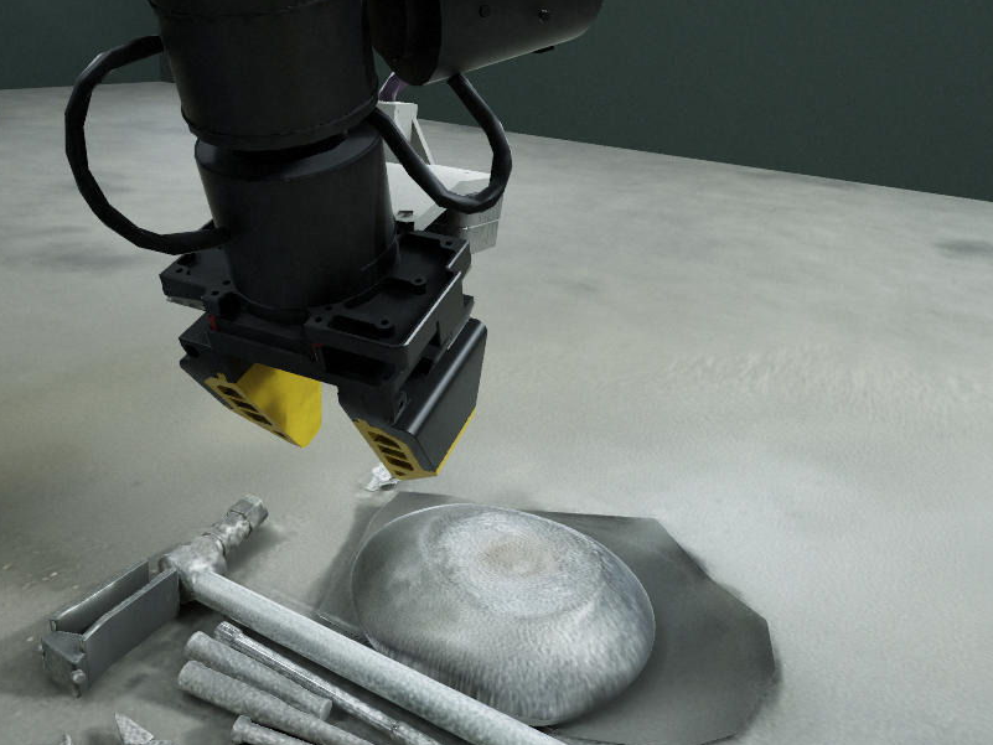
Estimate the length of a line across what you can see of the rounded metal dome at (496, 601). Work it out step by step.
Actual size ≈ 22.4 cm
Opposite edges: (369, 539), (640, 671)
Size in pixels = sqrt((640 - 369)^2 + (671 - 539)^2) = 301 px
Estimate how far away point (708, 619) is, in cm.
64.4
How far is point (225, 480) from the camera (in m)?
0.78
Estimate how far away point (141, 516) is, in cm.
72.0
